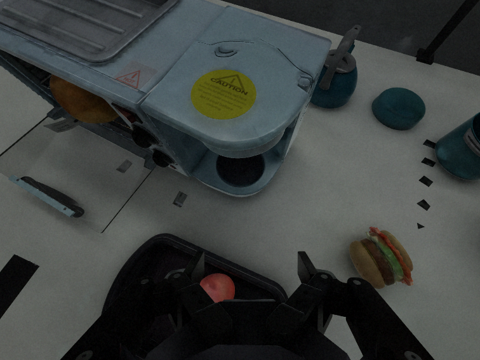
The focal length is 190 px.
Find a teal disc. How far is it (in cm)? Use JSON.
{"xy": [400, 117], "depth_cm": 40.6}
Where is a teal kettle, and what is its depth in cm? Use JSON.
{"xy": [333, 93], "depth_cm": 41.1}
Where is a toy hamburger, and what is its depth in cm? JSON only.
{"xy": [381, 260], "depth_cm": 25.7}
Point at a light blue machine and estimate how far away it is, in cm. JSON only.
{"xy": [165, 85], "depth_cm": 18.4}
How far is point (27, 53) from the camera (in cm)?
20.3
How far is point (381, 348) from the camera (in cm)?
7.6
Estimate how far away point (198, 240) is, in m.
0.326
